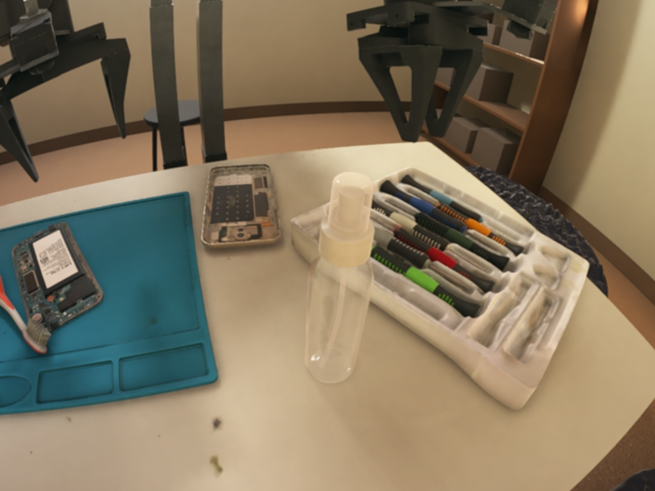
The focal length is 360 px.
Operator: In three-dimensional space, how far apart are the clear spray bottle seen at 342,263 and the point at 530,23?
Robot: 18 cm
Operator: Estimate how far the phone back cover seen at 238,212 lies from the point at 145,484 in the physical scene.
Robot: 25 cm
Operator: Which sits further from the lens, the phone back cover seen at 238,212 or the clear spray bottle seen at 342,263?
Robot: the phone back cover
